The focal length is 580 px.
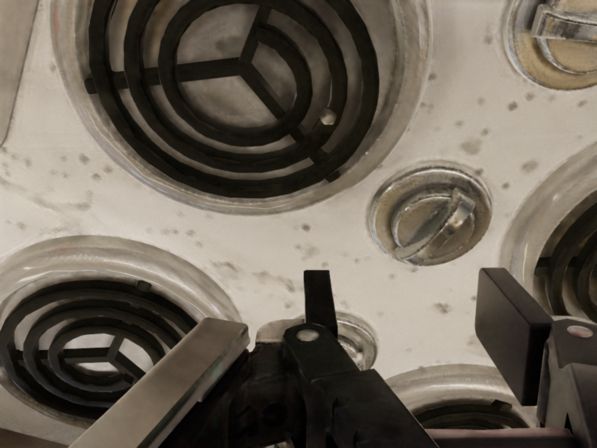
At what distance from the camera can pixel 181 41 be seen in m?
0.203

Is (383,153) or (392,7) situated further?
(383,153)

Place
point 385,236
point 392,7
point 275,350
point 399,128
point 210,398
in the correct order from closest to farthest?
1. point 210,398
2. point 275,350
3. point 392,7
4. point 399,128
5. point 385,236

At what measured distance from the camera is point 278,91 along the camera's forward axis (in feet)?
0.702

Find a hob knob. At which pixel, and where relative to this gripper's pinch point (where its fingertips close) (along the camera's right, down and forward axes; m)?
(441, 209), offset (0.028, -0.026, 0.068)

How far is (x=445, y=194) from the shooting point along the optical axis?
0.772 feet

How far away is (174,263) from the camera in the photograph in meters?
0.262

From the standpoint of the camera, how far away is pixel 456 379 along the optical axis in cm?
30.5

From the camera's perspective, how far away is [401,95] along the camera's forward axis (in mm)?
209

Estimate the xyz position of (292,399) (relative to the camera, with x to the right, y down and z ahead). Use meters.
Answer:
(-0.001, 0.037, 0.121)

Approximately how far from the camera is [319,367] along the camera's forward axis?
4.29 inches

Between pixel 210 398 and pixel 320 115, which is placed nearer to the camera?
pixel 210 398

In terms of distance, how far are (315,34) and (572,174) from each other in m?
0.122

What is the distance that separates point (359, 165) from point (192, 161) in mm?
66

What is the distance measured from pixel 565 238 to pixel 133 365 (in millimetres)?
215

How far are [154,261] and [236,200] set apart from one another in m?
0.052

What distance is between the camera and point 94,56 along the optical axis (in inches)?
7.64

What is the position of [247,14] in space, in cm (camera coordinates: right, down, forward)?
(-1.7, -7.1, 19.8)
